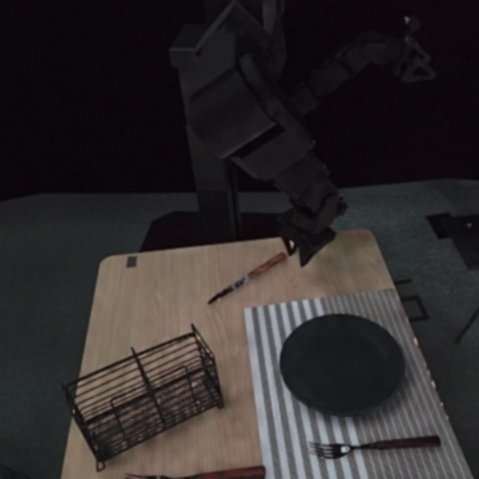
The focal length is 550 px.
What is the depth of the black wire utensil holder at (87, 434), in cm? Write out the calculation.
Physical size ≈ 20.8 cm
Opposite edges: (78, 428), (214, 358)
Apparent size = √((214 − 78)² + (428 − 358)²) = 153 px
Distance = focal length × physical size ÷ apparent size = 550 × 20.8 ÷ 153 = 74.8 cm
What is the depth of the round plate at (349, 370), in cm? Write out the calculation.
Physical size ≈ 21.1 cm
Opposite edges: (279, 365), (404, 365)
Apparent size = 404 − 279 = 125 px
Distance = focal length × physical size ÷ apparent size = 550 × 21.1 ÷ 125 = 92.8 cm
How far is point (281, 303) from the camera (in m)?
1.077
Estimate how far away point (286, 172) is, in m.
0.833
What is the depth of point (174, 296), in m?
1.097
